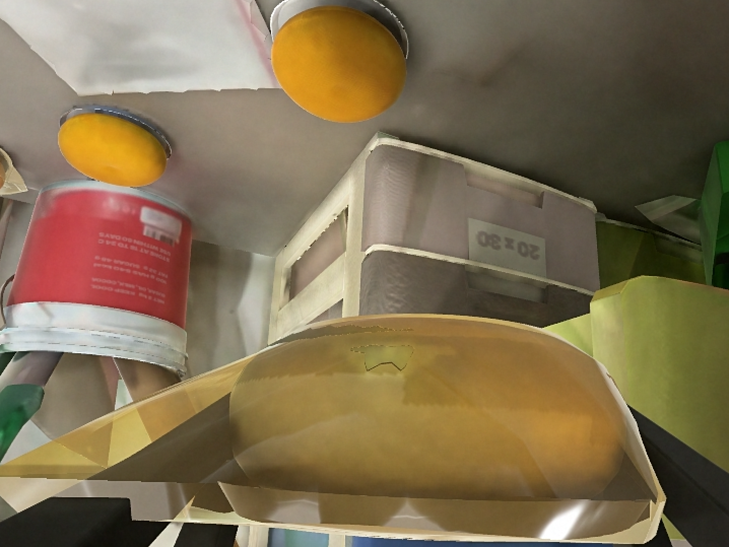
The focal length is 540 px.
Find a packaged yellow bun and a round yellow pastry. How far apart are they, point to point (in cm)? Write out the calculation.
Packaged yellow bun: at (272, 430), depth ≈ 7.7 cm
Round yellow pastry: at (336, 47), depth ≈ 32.1 cm
Difference across the image ≈ 17.9 cm
Depth difference = 32.1 - 7.7 = 24.4 cm
Distance = √(difference across the image² + depth difference²) = √(17.9² + 24.4²) = 30.3 cm
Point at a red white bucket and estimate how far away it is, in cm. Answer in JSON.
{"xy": [125, 297], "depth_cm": 53.1}
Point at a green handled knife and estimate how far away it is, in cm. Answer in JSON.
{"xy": [0, 431], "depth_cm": 40.7}
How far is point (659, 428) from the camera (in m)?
0.10
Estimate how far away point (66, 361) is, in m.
0.56
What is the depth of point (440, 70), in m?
0.39
